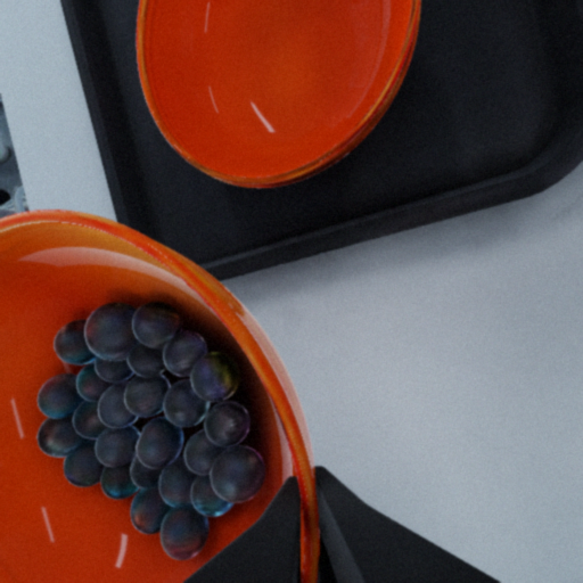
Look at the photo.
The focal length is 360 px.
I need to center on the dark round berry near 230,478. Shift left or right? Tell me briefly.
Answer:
Pretty sure it's left.
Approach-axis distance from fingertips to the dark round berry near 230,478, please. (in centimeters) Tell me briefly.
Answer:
1.8 cm forward.
